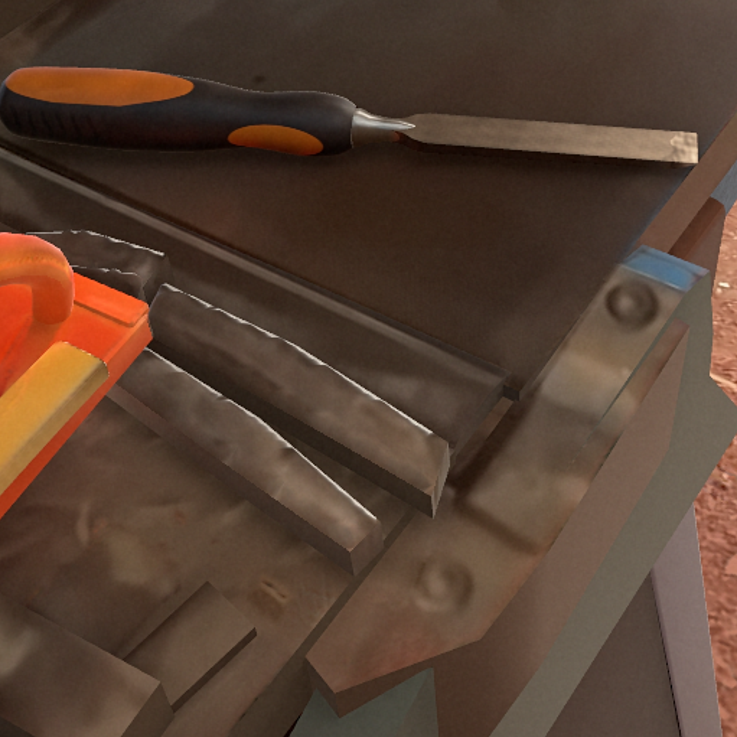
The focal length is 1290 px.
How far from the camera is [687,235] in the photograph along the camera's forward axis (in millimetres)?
549

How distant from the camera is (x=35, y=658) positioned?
0.35 metres

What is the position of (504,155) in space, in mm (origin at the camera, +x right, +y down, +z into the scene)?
(52, -82, 489)

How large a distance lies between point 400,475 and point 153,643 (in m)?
0.09

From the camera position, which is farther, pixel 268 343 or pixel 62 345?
pixel 268 343

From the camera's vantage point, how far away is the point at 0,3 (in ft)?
1.86

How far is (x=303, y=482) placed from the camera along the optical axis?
0.38 m

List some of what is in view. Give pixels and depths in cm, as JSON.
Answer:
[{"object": "dark brown block", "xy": [15, 688], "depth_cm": 34.1}]

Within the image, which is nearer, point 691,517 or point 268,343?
point 268,343

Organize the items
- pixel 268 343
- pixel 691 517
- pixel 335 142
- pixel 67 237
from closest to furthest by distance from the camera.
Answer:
1. pixel 268 343
2. pixel 67 237
3. pixel 335 142
4. pixel 691 517

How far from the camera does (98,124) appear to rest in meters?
0.50

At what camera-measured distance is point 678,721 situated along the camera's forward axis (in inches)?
36.10

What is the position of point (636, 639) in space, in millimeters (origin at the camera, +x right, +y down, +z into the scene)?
(158, 159, 753)

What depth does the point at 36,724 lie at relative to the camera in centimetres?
33.4

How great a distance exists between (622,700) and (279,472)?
45.8 cm

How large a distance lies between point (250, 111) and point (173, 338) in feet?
0.37

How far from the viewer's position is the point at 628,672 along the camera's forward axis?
762mm

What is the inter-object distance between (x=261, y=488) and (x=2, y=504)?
7.4 centimetres
